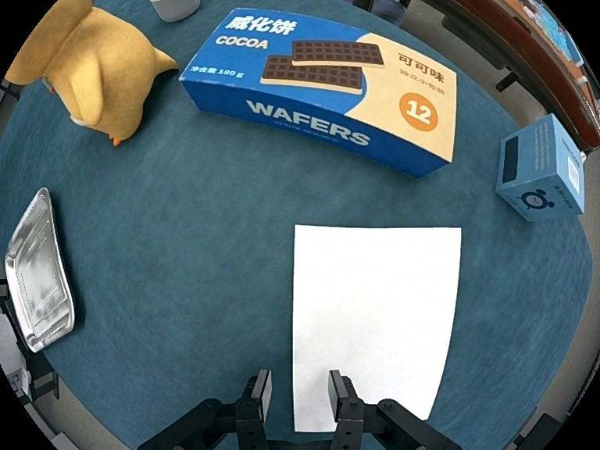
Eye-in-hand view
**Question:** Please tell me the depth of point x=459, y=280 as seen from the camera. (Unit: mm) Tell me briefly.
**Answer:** 170 mm from the camera.

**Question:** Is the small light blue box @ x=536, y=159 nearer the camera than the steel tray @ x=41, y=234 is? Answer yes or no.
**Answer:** yes

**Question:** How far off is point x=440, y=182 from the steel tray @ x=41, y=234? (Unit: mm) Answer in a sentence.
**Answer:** That's roughly 489 mm.

